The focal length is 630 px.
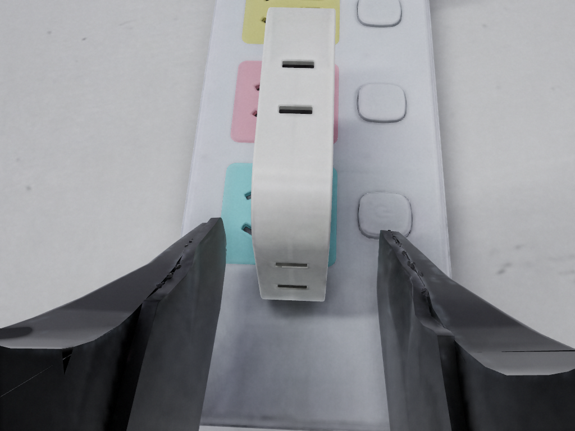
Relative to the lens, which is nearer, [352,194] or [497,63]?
[352,194]

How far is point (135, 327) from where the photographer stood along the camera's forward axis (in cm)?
9.4

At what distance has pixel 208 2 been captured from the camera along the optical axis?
27.2 centimetres

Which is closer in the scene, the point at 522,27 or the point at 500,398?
the point at 500,398

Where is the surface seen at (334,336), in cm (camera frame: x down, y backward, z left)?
(3.2, -16.7, -1.3)

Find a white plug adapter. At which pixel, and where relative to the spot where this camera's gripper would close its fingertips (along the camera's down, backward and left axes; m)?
(277, 234), offset (0.002, 0.019, 0.005)

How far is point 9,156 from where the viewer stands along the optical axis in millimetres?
235

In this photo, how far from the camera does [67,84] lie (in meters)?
0.251

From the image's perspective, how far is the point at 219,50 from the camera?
0.712ft

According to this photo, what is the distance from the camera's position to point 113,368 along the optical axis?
8.4cm

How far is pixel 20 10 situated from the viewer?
27.2cm

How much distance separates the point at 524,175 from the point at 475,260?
0.040 metres

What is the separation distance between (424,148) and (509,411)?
0.141 meters

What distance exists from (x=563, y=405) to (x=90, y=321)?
6.2 centimetres

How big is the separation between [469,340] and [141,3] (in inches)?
9.25

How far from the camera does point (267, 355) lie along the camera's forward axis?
0.165 metres

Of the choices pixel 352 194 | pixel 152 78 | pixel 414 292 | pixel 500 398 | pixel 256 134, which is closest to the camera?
pixel 500 398

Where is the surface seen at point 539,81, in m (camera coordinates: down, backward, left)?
(-0.053, -0.247, -0.100)
